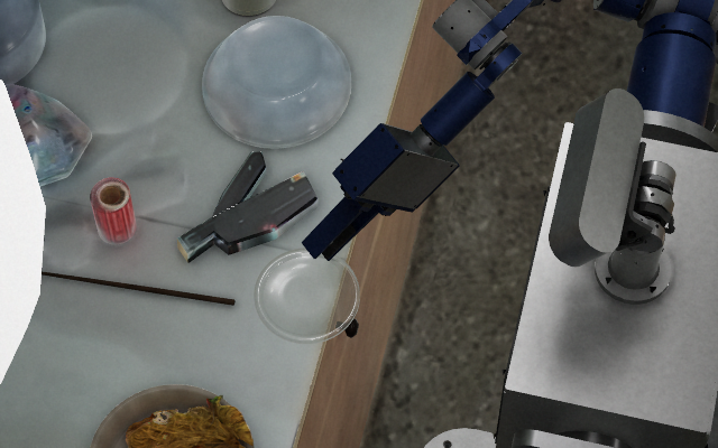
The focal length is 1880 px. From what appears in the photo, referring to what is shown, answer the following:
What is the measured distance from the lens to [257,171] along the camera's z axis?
7.819ft

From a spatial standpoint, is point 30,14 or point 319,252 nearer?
point 319,252

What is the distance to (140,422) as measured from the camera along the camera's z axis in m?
2.23

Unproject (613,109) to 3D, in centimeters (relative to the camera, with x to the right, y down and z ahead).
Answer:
(21.0, -9.5, 156.0)

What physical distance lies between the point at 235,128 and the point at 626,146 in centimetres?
94.8

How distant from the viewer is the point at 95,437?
7.196 ft

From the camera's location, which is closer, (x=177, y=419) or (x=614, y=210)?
(x=614, y=210)

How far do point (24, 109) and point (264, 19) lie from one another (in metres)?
0.33

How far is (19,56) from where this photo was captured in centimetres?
244.1

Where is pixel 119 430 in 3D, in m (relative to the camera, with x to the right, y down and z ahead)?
(-0.282, 0.244, 2.223)

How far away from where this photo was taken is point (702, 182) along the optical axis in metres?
1.72

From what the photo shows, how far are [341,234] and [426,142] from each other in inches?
6.37

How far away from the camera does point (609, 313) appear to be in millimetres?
1654

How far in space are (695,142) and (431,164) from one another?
18.51 inches

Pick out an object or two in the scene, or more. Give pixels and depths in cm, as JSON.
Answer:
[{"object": "dark brown chopstick", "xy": [195, 296], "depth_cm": 230.9}, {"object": "translucent plastic bowl", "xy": [274, 82], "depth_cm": 240.7}, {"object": "clear round plastic lid", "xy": [298, 290], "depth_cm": 231.6}, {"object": "shallow bowl", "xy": [103, 436], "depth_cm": 220.0}]

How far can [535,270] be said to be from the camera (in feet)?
5.50

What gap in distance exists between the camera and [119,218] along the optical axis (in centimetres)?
229.9

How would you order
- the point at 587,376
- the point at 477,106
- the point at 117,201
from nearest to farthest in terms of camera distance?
the point at 587,376
the point at 477,106
the point at 117,201
